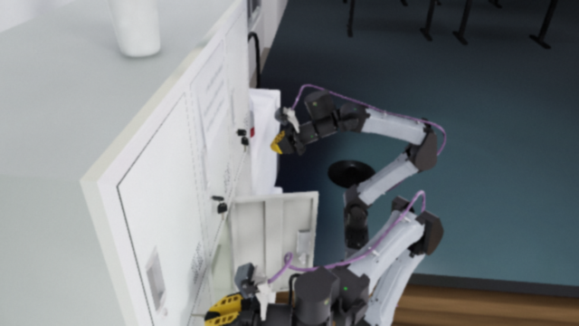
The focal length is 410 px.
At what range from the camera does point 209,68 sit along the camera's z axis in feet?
2.673

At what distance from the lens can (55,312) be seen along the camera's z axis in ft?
1.807

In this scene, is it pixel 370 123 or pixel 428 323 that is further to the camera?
pixel 428 323

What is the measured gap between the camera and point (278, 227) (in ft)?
4.095

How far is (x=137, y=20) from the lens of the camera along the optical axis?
2.248 feet

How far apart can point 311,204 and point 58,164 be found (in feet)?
2.829

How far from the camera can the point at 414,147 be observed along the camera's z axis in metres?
1.205

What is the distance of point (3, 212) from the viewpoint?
0.453 meters

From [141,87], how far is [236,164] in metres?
0.600

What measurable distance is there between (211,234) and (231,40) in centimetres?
47.7

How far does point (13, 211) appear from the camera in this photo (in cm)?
45.1

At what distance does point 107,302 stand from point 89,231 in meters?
0.127

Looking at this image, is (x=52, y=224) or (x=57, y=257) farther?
(x=57, y=257)

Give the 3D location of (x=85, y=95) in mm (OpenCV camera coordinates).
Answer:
(-295, -97, 588)

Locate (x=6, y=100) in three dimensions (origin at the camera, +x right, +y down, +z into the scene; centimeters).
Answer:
(-39.6, -8.8, 56.9)

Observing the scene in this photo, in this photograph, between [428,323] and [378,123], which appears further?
[428,323]

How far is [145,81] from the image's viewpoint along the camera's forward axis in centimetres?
63.8

